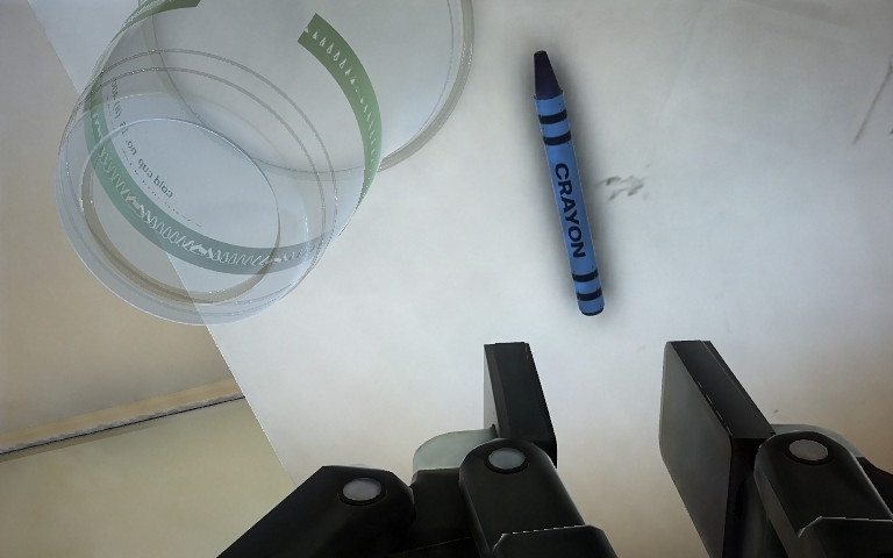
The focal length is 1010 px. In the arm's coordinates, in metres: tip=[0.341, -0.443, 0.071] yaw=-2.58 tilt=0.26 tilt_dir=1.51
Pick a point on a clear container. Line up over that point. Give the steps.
Clear container: pixel (165, 167)
Going straight down, the gripper lands at: (588, 102)
Offset right in the picture: about -0.083 m
Offset up in the picture: about 0.024 m, after correcting for the viewing angle (in raw pixels, the point is below the landing spot)
Picture right, in the arm's axes = (cos(yaw), sin(yaw)) = (cos(-2.58), sin(-2.58)) = (-0.846, -0.533)
Picture up, in the arm's axes = (-sin(yaw), cos(yaw)) = (0.533, -0.846)
Move = offset right * picture right + offset up * picture up = -0.083 * (-0.846, -0.533) + 0.024 * (0.533, -0.846) = (0.083, 0.024) m
New position = tip + move = (0.341, -0.443) + (0.083, 0.024) = (0.424, -0.419) m
Length of the move = sqrt(0.083^2 + 0.024^2) = 0.086 m
Lined up already (within 0.02 m)? 0.086 >= 0.02, so no
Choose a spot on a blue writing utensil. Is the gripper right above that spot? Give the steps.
Blue writing utensil: pixel (563, 157)
Going straight down, the gripper lands at: (588, 102)
Offset right in the picture: about -0.006 m
Offset up in the picture: about -0.014 m
Picture right, in the arm's axes = (cos(yaw), sin(yaw)) = (cos(-2.58), sin(-2.58)) = (-0.846, -0.533)
Picture up, in the arm's axes = (-sin(yaw), cos(yaw)) = (0.533, -0.846)
Move = offset right * picture right + offset up * picture up = -0.006 * (-0.846, -0.533) + (-0.014) * (0.533, -0.846) = (-0.002, 0.015) m
New position = tip + move = (0.341, -0.443) + (-0.002, 0.015) = (0.339, -0.428) m
Length of the move = sqrt((-0.002)^2 + 0.015^2) = 0.015 m
Lined up (within 0.02 m)? 0.015 < 0.02, so yes
